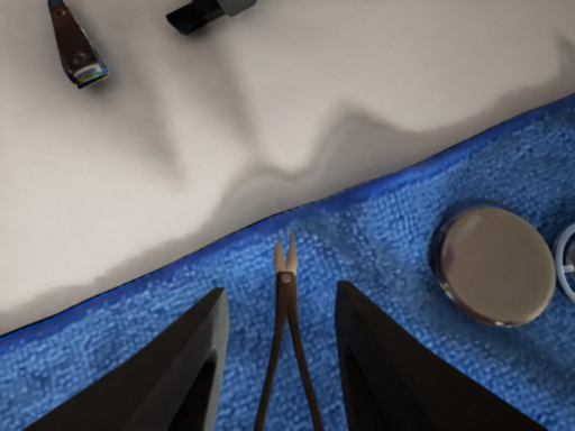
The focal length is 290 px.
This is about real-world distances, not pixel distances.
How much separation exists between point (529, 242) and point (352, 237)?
62mm

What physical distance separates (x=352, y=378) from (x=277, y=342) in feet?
0.110

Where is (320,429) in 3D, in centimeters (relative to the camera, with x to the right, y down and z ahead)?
(1.0, 6.4, 8.5)

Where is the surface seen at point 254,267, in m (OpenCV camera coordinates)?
(-0.012, 0.018, 0.101)

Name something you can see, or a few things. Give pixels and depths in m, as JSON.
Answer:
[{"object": "nail clipper", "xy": [76, 54], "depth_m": 0.112}, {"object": "plastic movement ring", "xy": [557, 258], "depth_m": 0.101}, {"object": "small brown pliers", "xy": [289, 276], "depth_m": 0.095}, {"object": "small black brush", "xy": [212, 11], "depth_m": 0.124}]

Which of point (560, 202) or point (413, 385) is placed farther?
point (560, 202)

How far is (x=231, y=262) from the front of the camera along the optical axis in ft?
0.335

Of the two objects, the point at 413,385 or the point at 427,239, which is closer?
the point at 413,385

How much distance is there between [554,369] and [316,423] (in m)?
0.081

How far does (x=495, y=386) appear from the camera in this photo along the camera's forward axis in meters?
0.094

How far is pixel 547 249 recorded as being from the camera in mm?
100

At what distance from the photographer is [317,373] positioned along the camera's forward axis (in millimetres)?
94

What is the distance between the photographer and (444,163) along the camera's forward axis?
111 millimetres

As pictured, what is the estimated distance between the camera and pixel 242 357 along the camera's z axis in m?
0.095

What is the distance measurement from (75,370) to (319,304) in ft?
0.273

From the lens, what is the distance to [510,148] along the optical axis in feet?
0.376

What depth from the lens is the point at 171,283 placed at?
0.100m
